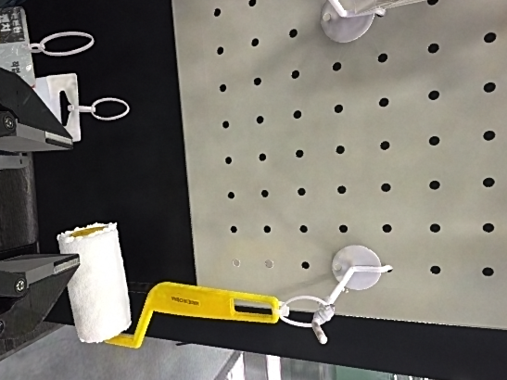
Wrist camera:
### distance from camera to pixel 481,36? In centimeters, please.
21

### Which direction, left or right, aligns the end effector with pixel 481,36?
right

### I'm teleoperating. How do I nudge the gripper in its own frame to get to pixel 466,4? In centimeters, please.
right by 22, then up by 12, then forward by 8

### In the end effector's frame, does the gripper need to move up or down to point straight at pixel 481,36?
up

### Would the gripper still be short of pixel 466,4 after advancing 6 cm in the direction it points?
yes

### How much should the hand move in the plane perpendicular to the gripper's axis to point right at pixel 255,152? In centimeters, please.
right by 10, then up by 4

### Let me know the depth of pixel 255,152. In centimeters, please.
27

